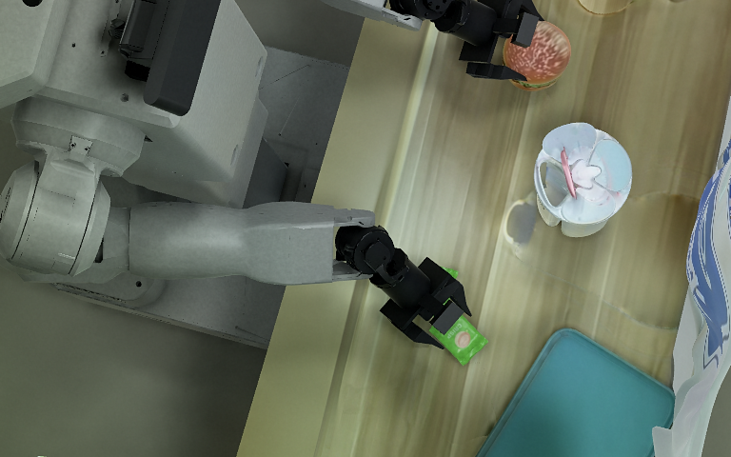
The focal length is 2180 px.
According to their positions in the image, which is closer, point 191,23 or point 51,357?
point 191,23

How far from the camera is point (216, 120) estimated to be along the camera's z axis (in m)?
2.643

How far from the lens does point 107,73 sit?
244.4 centimetres

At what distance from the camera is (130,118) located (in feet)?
8.030

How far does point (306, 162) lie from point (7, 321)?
0.672m

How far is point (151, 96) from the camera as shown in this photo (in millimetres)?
2329

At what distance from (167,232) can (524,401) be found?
597 millimetres

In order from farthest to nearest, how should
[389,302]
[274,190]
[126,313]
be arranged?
[126,313] → [274,190] → [389,302]

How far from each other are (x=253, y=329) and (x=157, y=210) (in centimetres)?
79.3

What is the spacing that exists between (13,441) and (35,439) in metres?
0.040

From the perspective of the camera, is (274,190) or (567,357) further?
(274,190)

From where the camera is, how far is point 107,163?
2520mm

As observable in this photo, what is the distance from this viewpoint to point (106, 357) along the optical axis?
13.015 feet

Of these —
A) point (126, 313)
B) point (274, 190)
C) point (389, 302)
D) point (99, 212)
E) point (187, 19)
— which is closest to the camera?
point (187, 19)

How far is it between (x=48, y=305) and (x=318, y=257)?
116.6 centimetres

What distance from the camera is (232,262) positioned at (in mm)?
2944

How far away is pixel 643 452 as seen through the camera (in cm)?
312.7

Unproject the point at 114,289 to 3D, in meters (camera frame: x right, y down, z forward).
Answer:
(-0.416, 0.102, 3.625)

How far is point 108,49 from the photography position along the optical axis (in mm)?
2447

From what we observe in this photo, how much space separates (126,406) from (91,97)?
5.205 feet

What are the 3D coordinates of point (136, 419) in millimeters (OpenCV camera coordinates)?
(-414, 345, 3948)

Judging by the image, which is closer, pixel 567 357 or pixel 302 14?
pixel 567 357

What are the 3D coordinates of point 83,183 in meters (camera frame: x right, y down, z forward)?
(-0.324, -0.052, 2.507)
